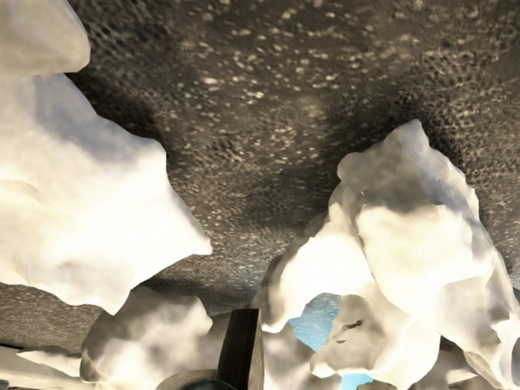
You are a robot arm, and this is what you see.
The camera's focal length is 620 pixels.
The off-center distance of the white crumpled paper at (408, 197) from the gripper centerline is 0.4cm to the left.
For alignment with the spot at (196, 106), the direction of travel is left.
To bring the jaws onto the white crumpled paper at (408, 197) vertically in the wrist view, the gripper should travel 3.2cm up.
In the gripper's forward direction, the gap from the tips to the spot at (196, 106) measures 2.7cm.
